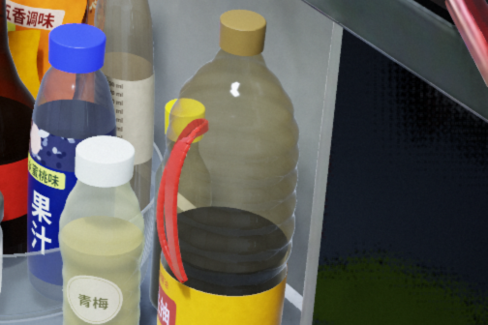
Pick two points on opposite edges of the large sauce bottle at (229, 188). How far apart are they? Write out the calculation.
Real size ~ 8.9 cm
Opposite edges: (159, 185), (296, 191)
Size in pixels = sqrt((296 - 159)**2 + (191 - 185)**2) = 137 px
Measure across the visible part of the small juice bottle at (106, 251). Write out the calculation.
Real size ~ 5.6 cm
Opposite edges: (61, 251), (143, 251)
Size in pixels = 143 - 61 = 82 px
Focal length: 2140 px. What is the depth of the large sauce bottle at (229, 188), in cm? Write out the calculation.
Depth = focal length * real size / size in pixels = 2140 * 8.9 / 137 = 139.0 cm
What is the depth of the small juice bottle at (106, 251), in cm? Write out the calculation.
Depth = focal length * real size / size in pixels = 2140 * 5.6 / 82 = 146.1 cm
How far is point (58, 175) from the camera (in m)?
1.49
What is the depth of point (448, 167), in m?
1.20
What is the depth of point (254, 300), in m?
1.39
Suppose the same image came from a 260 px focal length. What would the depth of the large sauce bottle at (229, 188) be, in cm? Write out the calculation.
Depth = focal length * real size / size in pixels = 260 * 8.9 / 137 = 16.9 cm
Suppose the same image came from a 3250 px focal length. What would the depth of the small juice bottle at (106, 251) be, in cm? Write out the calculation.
Depth = focal length * real size / size in pixels = 3250 * 5.6 / 82 = 222.0 cm
